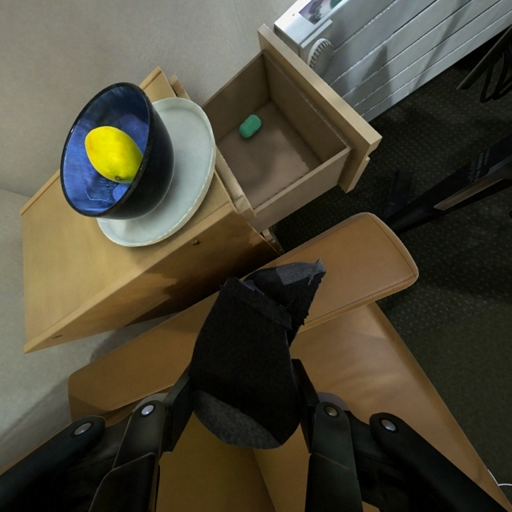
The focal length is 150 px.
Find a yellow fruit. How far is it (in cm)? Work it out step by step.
Location: (123, 158)
Endpoints: (101, 174), (123, 131)
Apparent span = sqrt((123 - 101)^2 + (174 - 131)^2) = 48 px
Real span: about 6.8 cm
Distance from the camera = focal length * real span / apparent span = 150 * 6.8 / 48 = 21.2 cm
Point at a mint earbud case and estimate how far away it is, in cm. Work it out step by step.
Location: (253, 124)
Endpoints: (242, 134), (258, 118)
Apparent span = sqrt((258 - 242)^2 + (134 - 118)^2) = 23 px
Real span: about 5.9 cm
Distance from the camera = focal length * real span / apparent span = 150 * 5.9 / 23 = 38.5 cm
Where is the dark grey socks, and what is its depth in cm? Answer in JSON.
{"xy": [272, 307], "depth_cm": 7.9}
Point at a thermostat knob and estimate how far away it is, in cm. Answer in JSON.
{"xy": [325, 47], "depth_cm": 35.3}
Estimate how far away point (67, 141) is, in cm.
22.5
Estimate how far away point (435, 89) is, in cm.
77.1
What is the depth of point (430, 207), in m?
0.440
